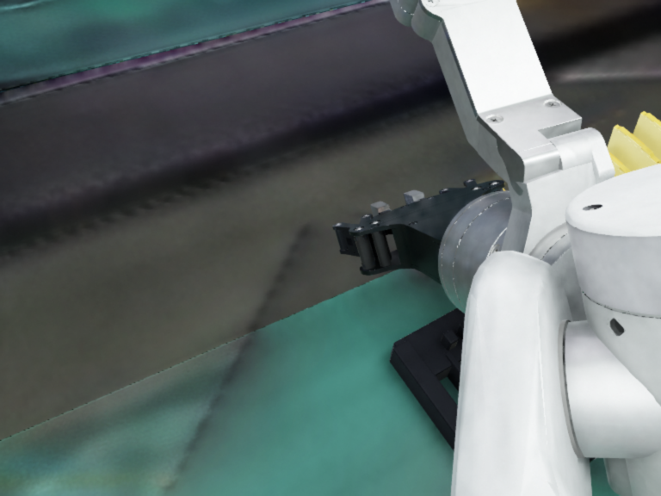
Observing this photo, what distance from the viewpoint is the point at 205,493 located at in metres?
0.467

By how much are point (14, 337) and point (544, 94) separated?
47.0 cm

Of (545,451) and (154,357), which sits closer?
(545,451)

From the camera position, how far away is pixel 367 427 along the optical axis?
50.3cm

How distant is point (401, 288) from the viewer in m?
0.580

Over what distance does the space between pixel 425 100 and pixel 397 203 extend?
0.519 ft

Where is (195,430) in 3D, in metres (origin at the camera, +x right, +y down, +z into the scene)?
(-0.103, 0.139, 0.494)

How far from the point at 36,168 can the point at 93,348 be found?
0.708 ft

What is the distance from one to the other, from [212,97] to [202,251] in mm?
207

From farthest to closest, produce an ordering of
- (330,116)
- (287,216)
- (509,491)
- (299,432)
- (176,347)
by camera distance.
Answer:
(330,116), (287,216), (176,347), (299,432), (509,491)

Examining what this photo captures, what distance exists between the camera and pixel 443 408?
19.26 inches

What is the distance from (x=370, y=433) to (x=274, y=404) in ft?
0.256

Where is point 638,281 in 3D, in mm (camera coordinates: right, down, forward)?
(66, 7, 138)

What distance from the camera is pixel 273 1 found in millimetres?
800

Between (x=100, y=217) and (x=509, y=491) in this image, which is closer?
(x=509, y=491)

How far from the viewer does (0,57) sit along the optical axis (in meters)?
0.704

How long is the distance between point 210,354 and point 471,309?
0.402 metres

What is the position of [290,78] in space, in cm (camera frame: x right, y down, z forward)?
(-4.6, -19.3, 73.7)

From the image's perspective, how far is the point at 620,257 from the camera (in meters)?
0.140

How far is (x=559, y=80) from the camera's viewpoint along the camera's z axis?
30.06 inches

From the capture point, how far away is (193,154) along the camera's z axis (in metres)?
0.660

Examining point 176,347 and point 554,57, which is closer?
point 176,347

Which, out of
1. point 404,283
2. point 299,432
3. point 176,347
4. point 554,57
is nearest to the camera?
point 299,432
